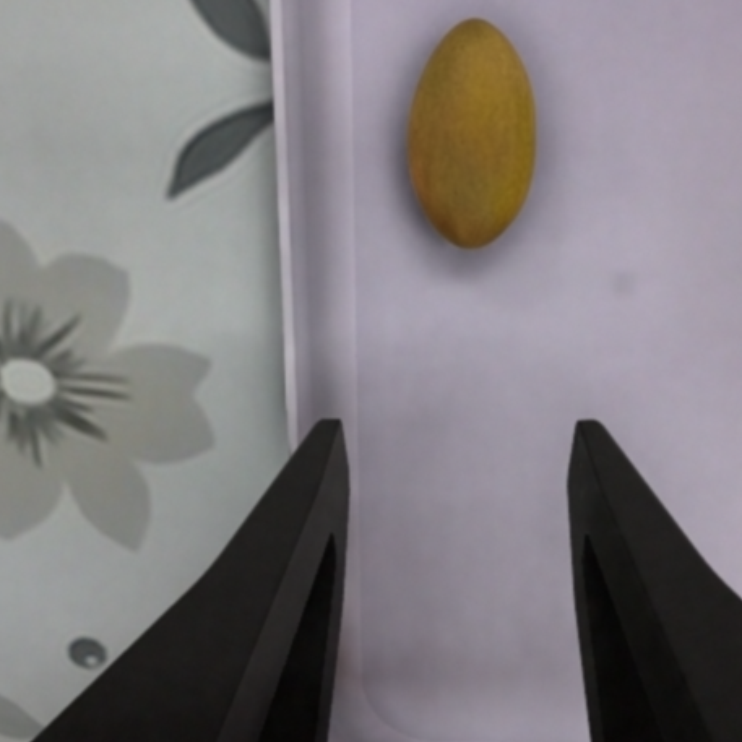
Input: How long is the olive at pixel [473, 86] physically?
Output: approx. 4 cm
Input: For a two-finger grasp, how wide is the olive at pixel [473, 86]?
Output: approx. 2 cm
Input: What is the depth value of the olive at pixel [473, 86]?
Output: approx. 13 cm
